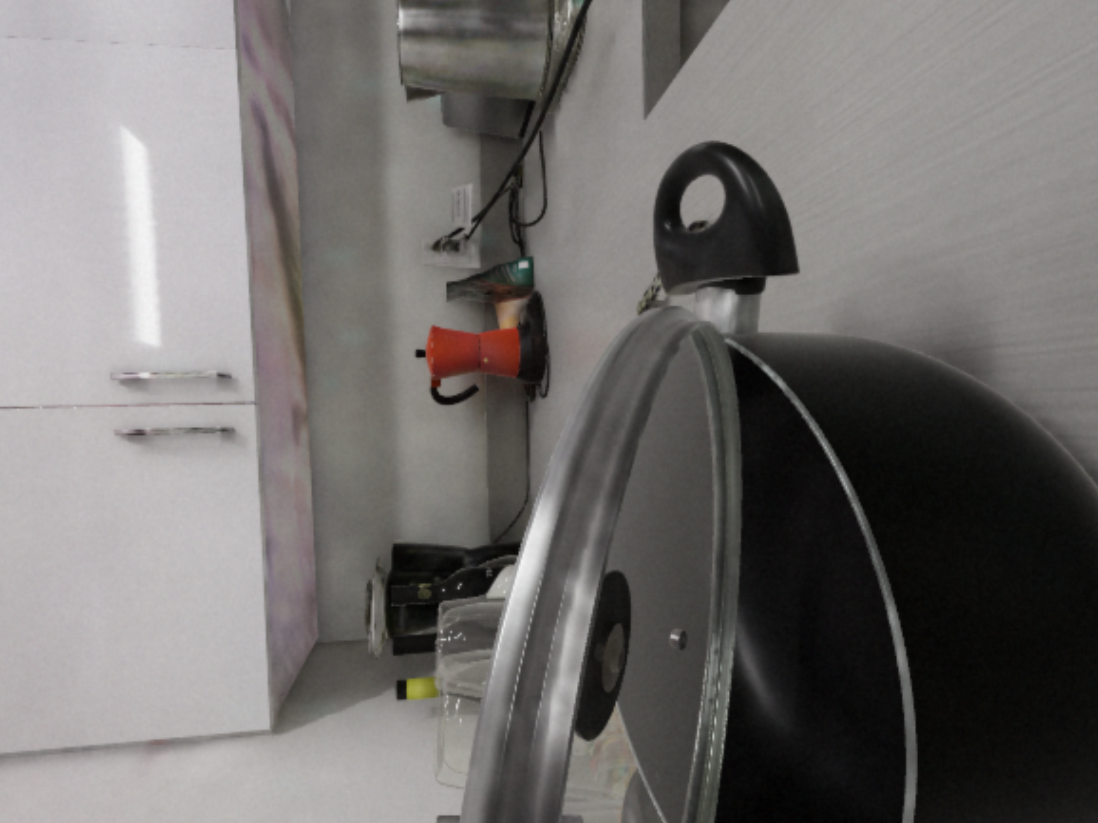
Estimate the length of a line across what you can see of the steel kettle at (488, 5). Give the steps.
Real size ≈ 22.5 cm
Opposite edges: (397, 5), (554, 5)
Size in the image = 554 − 397 = 157 px
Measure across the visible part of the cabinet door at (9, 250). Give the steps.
Real size ≈ 52.3 cm
Opposite edges: (9, 38), (9, 406)
Size in the image = 406 − 38 = 368 px
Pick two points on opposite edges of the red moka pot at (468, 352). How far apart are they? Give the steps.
Real size ≈ 17.6 cm
Opposite edges: (427, 364), (520, 364)
Size in the image = 520 − 427 = 93 px
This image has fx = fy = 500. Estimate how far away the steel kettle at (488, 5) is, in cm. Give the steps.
Distance from the camera = focal length × real size / size in the image = 500 × 22.5 / 157 = 71.7 cm
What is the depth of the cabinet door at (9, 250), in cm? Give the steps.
Distance from the camera = focal length × real size / size in the image = 500 × 52.3 / 368 = 71.1 cm
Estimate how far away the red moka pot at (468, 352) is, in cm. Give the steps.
Distance from the camera = focal length × real size / size in the image = 500 × 17.6 / 93 = 94.6 cm
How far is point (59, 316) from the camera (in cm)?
72.6
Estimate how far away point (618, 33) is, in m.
0.549
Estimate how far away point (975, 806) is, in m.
0.120
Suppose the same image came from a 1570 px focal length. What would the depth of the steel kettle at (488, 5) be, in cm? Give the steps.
Distance from the camera = focal length × real size / size in the image = 1570 × 22.5 / 157 = 225.0 cm
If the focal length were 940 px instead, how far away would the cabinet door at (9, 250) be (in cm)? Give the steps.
Distance from the camera = focal length × real size / size in the image = 940 × 52.3 / 368 = 133.6 cm
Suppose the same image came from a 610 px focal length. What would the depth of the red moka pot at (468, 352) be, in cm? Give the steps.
Distance from the camera = focal length × real size / size in the image = 610 × 17.6 / 93 = 115.4 cm
